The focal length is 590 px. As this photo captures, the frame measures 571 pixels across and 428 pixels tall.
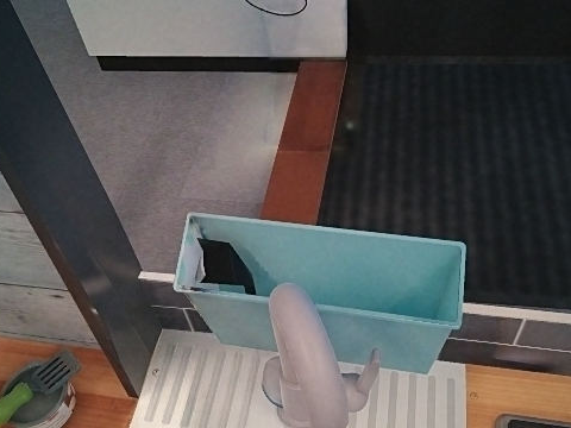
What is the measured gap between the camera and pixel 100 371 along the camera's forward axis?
61.1 centimetres

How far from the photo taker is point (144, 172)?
1.550 m

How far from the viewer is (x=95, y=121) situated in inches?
67.20

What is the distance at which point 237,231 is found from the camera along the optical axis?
1.583 ft

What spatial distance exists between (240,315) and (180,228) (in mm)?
951

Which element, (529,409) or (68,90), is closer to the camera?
(529,409)

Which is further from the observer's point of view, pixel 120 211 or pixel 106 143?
pixel 106 143

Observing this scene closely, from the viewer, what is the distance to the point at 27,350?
63.5 cm

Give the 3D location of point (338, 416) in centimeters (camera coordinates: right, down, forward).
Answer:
(3.2, 12.3, 35.7)

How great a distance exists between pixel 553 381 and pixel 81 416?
46.1 centimetres

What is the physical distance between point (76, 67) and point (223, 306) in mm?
1646

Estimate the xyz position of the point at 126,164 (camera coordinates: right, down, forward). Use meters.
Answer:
(-0.429, -0.133, 1.577)

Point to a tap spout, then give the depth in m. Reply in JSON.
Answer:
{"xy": [325, 389], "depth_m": 0.348}

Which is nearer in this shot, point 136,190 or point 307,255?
point 307,255

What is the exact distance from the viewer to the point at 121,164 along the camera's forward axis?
5.181ft

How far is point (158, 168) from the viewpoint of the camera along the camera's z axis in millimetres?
1556

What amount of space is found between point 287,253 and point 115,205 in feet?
3.561

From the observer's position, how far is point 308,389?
1.148 ft
